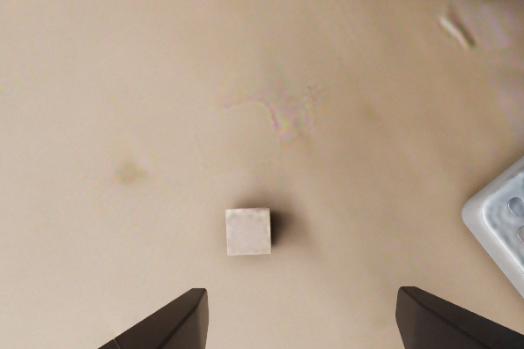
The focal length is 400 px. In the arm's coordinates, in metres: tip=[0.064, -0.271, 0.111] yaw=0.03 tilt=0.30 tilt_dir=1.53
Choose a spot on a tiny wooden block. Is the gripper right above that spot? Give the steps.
Tiny wooden block: at (248, 241)
Where the gripper would land: (284, 269)
Offset right in the picture ~ -0.016 m
Offset up in the picture ~ 0.015 m
Picture right, in the arm's axes = (cos(yaw), sin(yaw)) = (cos(0.03), sin(0.03)) = (1.000, 0.030)
Picture up, in the arm's axes = (-sin(yaw), cos(yaw)) = (-0.030, 1.000)
Move = offset right * picture right + offset up * picture up = -0.016 * (1.000, 0.030) + 0.015 * (-0.030, 1.000) = (-0.016, 0.015) m
Goal = tip + move = (0.064, -0.271) + (-0.016, 0.015) = (0.048, -0.256) m
Length of the move = sqrt((-0.016)**2 + 0.015**2) = 0.022 m
Lined up (within 0.02 m)? 0.022 >= 0.02, so no
